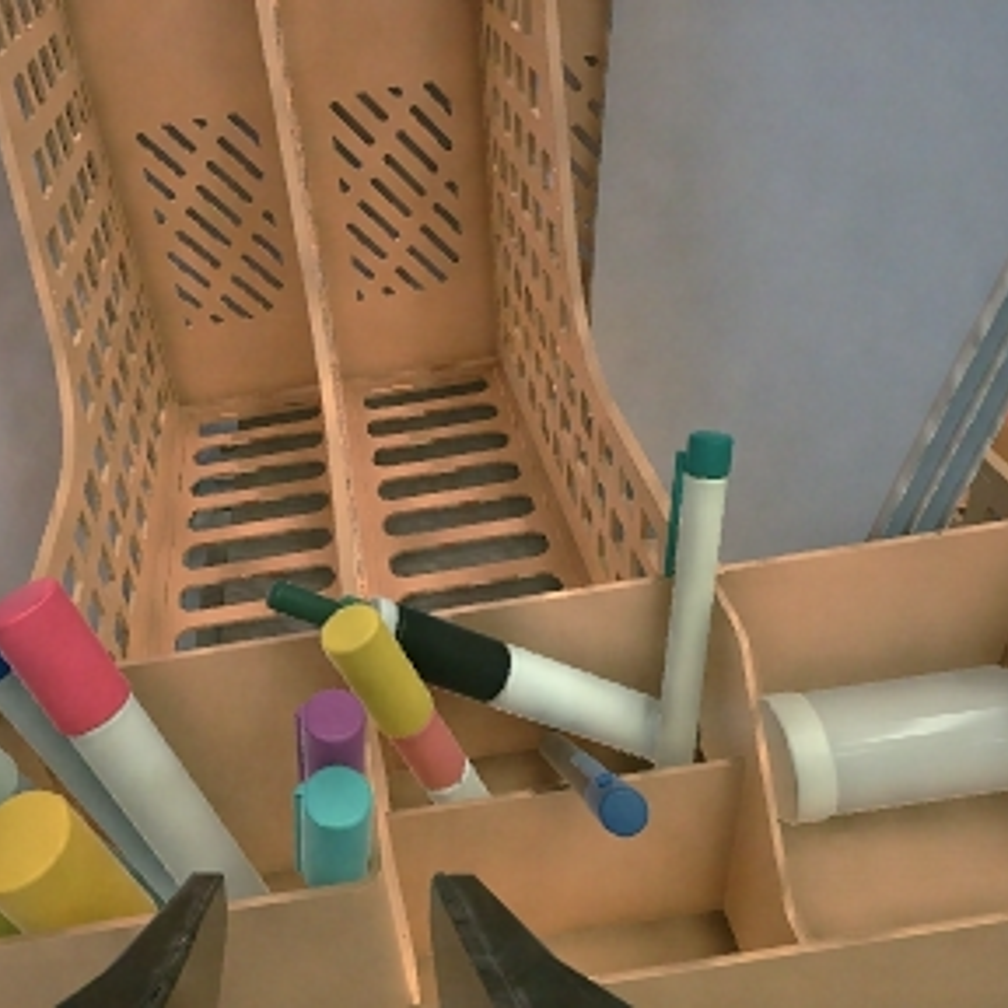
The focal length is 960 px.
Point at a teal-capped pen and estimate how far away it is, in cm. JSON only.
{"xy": [348, 824], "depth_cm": 15.5}
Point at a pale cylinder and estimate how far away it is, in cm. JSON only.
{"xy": [950, 712], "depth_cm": 22.2}
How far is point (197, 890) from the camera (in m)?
0.13
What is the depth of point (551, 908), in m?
0.23
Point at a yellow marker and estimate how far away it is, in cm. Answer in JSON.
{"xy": [33, 827], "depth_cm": 16.6}
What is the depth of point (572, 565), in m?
0.35
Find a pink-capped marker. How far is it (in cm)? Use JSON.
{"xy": [190, 845], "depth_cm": 21.7}
